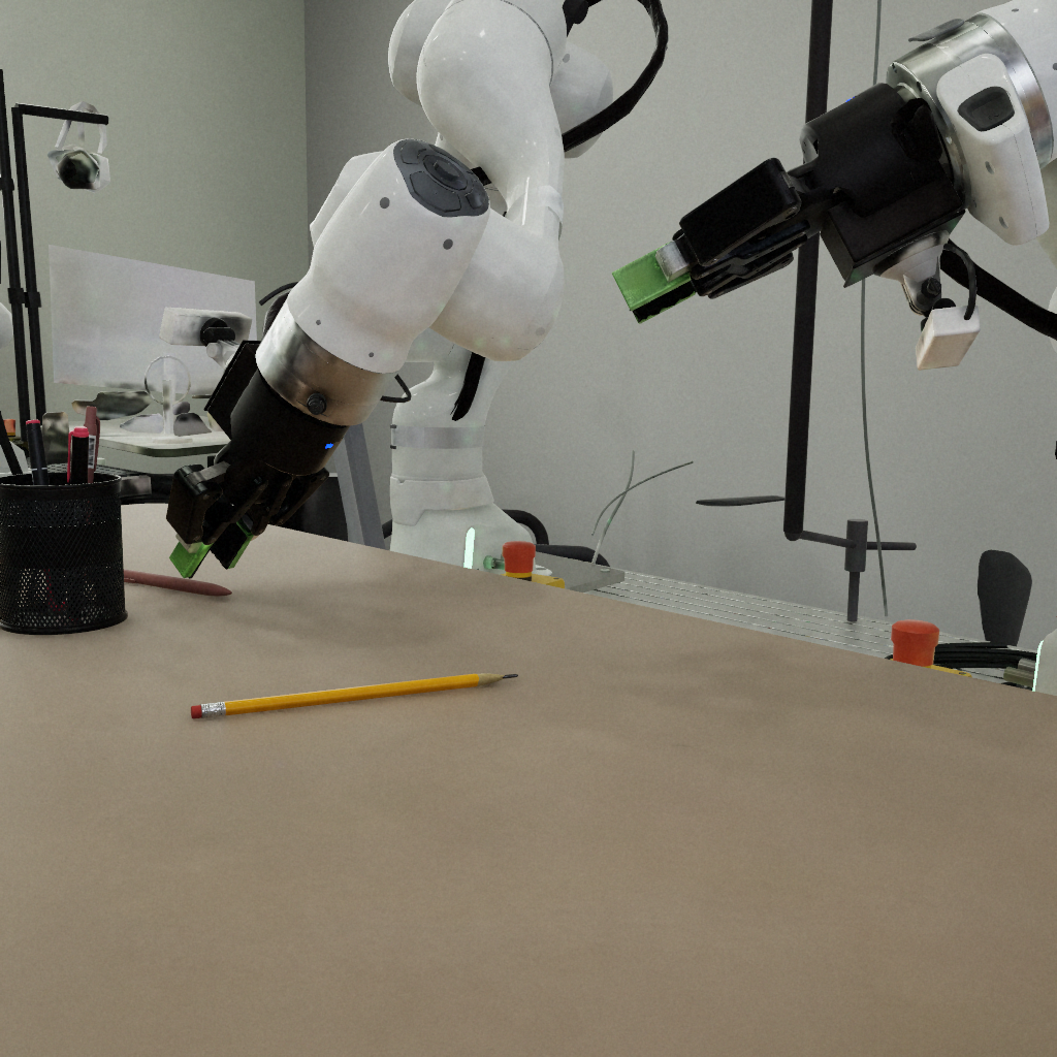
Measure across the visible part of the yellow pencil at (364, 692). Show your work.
Real span ≈ 18.3 cm
Opposite edges: (190, 712), (518, 675)
Apparent span = √((518 − 190)² + (712 − 675)²) = 330 px
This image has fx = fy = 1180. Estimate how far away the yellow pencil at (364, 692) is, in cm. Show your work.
Distance from the camera = focal length × real span / apparent span = 1180 × 18.3 / 330 = 65.4 cm
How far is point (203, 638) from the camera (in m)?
0.77
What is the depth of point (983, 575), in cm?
142.7
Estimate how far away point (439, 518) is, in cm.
139.8
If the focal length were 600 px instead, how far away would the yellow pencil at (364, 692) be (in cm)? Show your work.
Distance from the camera = focal length × real span / apparent span = 600 × 18.3 / 330 = 33.3 cm
